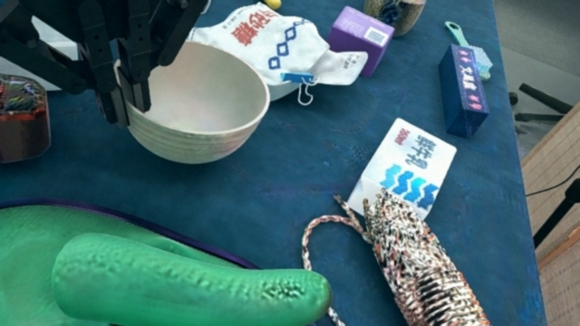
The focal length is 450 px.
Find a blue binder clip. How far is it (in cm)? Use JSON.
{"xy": [297, 78], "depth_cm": 44.4}
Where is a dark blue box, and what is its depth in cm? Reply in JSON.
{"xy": [454, 80], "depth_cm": 55.1}
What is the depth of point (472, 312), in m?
0.283
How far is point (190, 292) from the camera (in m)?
0.227
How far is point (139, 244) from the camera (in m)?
0.233
